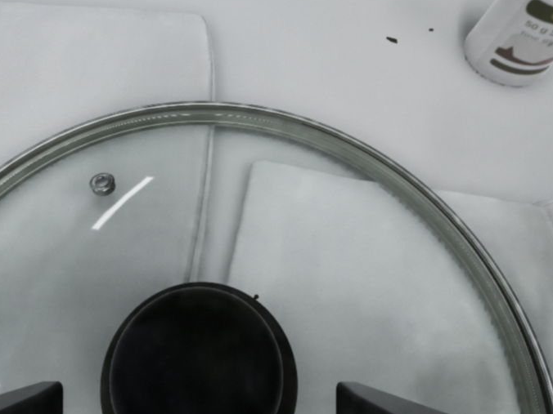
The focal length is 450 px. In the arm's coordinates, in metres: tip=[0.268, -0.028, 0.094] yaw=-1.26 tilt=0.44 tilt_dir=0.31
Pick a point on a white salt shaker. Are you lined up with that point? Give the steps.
White salt shaker: at (515, 33)
Spot straight below the gripper: (200, 409)
Offset right in the picture ≈ 0.145 m
Offset up in the picture ≈ 0.164 m
Picture right, in the arm's axes = (cos(yaw), sin(yaw)) = (cos(-1.26), sin(-1.26)) = (0.306, -0.952)
Picture up, in the arm's axes = (-sin(yaw), cos(yaw)) = (0.952, 0.306)
Move = offset right × picture right + offset up × picture up = 0.145 × (0.306, -0.952) + 0.164 × (0.952, 0.306) = (0.200, -0.088) m
Target = tip + move = (0.268, -0.028) + (0.200, -0.088) = (0.468, -0.116) m
Distance to move = √(0.200² + (-0.088)²) = 0.219 m
Lined up (within 0.02 m)? 0.219 ≥ 0.02, so no
